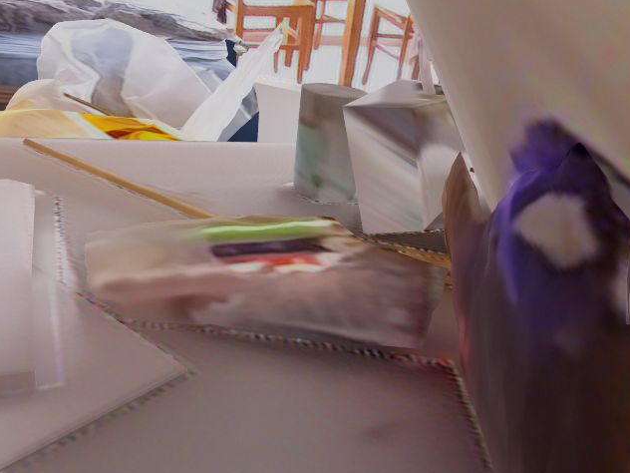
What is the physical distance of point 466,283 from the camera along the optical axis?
241 millimetres

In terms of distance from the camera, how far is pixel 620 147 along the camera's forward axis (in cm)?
13.7

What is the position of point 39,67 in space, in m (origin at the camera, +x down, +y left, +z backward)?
(-0.230, 0.375, -0.837)

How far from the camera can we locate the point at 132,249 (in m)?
0.295

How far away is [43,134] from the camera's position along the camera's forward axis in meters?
0.611

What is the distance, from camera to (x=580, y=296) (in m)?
0.134

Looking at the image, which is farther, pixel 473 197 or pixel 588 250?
pixel 473 197

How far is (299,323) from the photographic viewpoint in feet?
0.852

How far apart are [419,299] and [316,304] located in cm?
4.8

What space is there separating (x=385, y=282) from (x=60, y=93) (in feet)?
2.076

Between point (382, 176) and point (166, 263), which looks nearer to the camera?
point (166, 263)

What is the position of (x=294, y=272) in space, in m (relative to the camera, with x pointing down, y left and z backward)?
(0.017, 0.010, -0.286)

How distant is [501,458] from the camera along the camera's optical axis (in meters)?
0.187

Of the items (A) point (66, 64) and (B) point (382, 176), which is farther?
(A) point (66, 64)

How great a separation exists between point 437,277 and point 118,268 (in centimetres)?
15.0

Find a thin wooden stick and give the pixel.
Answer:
[140,189]

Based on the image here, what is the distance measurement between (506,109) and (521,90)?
14mm

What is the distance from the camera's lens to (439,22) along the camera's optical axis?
182 mm
